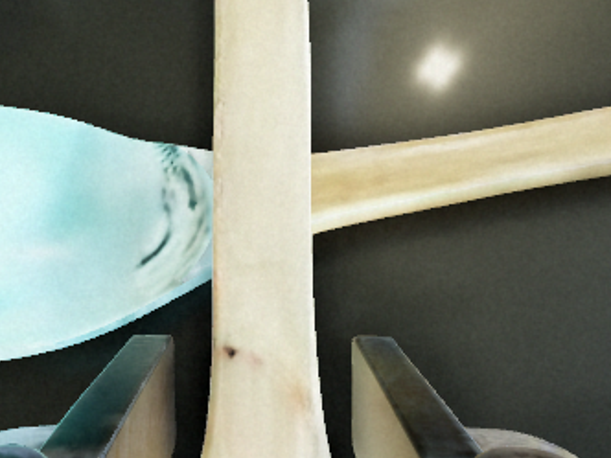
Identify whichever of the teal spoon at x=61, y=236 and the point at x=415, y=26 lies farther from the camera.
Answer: The point at x=415, y=26
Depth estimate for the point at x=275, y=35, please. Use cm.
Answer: 10.4 cm
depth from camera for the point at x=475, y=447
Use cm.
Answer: 4.8 cm
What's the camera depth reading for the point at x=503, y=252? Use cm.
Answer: 11.1 cm
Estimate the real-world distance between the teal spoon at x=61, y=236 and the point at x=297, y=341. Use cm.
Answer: 6.4 cm
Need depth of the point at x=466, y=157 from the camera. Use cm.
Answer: 10.6 cm
